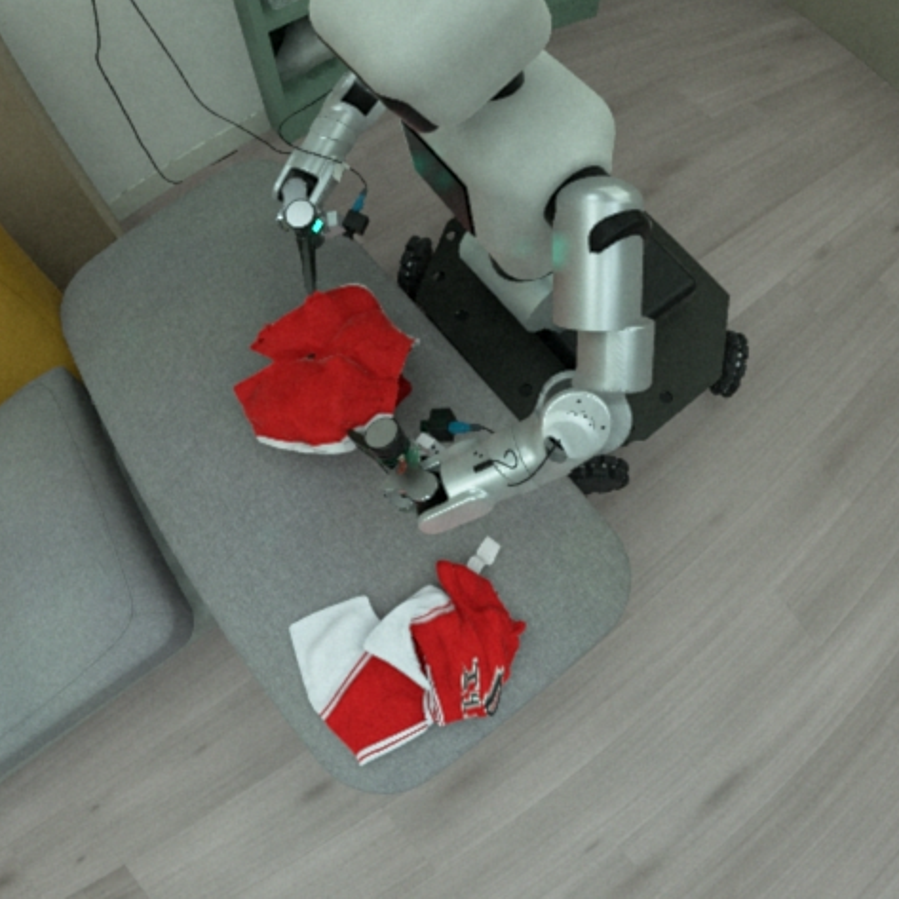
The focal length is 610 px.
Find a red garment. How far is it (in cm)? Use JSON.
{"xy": [293, 401], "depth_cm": 78.5}
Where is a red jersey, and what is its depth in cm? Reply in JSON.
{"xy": [362, 687], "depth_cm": 76.7}
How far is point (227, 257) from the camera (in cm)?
97.2
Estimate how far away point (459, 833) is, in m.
1.028
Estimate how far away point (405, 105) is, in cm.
40.7
